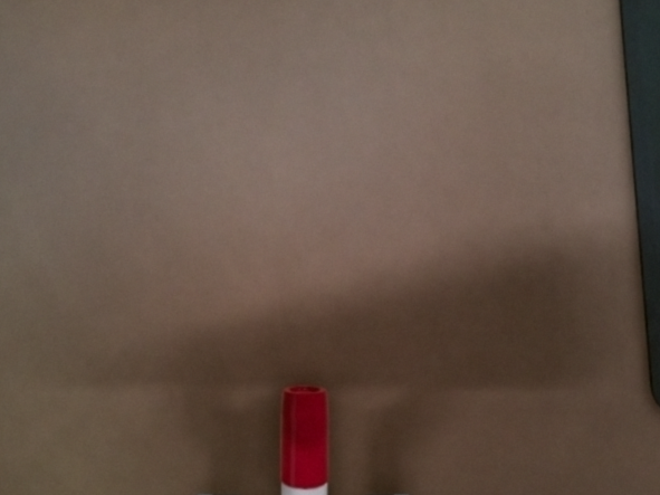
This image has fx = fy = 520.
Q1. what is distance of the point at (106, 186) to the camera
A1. 18.7 centimeters

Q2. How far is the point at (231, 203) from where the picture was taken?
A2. 19.0 centimeters

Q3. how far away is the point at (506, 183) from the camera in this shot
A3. 19.7 centimeters

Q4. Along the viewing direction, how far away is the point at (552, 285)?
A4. 19.4 centimeters

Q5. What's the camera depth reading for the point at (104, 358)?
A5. 18.2 centimeters

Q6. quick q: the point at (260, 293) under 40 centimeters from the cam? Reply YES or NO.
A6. YES

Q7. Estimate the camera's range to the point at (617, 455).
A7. 19.0 centimeters

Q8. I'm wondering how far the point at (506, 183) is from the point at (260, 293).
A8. 9.9 centimeters

